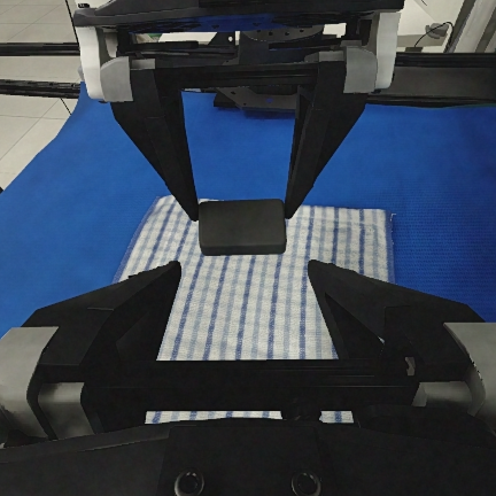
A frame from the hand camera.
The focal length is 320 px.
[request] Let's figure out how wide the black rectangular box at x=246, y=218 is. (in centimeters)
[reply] The black rectangular box at x=246, y=218: about 5 cm.
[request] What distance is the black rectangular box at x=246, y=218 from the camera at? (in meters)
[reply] 0.20 m.
